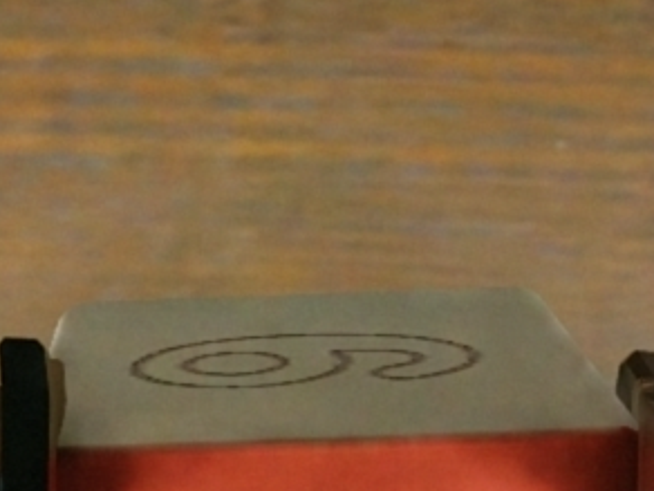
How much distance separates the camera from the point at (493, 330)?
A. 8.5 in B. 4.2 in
B. 4.2 in
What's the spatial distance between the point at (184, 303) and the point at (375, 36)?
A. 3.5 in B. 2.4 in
B. 2.4 in
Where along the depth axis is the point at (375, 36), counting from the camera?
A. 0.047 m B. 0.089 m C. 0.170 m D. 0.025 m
C. 0.170 m
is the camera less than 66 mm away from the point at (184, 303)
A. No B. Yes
A. No
